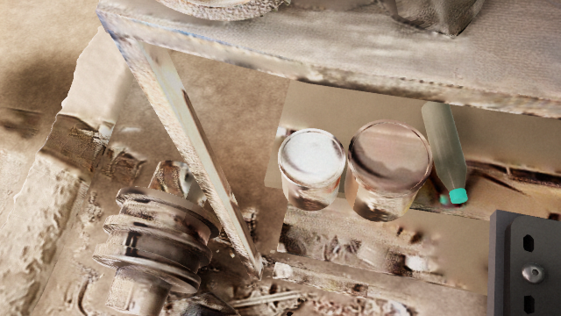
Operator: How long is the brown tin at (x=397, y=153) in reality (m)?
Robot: Around 0.139 m.
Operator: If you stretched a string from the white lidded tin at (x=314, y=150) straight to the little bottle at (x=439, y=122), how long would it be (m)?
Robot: Around 0.198 m.
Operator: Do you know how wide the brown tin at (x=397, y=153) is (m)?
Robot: Around 0.099 m.
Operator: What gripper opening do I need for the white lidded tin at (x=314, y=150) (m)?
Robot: Around 0.081 m.
